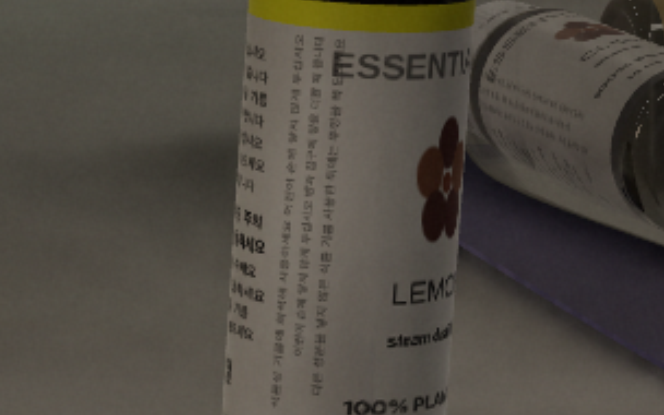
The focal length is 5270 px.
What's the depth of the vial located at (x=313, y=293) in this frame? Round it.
Roughly 55 centimetres

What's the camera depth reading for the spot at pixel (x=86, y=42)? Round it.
Roughly 93 centimetres

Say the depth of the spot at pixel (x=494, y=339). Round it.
Roughly 68 centimetres

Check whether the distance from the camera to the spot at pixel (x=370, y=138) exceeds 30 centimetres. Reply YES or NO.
YES

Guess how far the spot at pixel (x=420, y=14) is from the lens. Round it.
Roughly 55 centimetres

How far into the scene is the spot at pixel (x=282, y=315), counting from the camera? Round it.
Roughly 55 centimetres

